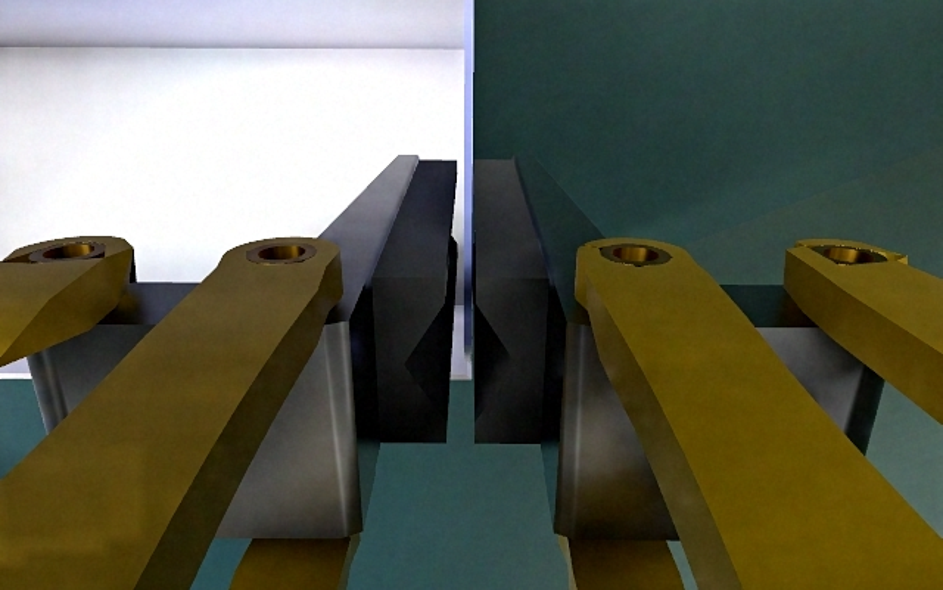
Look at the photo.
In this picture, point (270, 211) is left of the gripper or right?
left

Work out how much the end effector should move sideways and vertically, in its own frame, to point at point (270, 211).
It's 6.6 cm left and 2.3 cm down in the gripper's frame.

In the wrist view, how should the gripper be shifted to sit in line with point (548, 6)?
It needs 3.1 cm right and 4.2 cm up.

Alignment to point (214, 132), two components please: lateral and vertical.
Approximately 8.4 cm left and 0.2 cm up.

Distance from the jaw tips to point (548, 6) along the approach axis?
About 15.4 cm along the axis.

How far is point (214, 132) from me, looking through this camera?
It's 22.0 cm away.

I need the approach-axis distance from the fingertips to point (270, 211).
Roughly 8.9 cm.

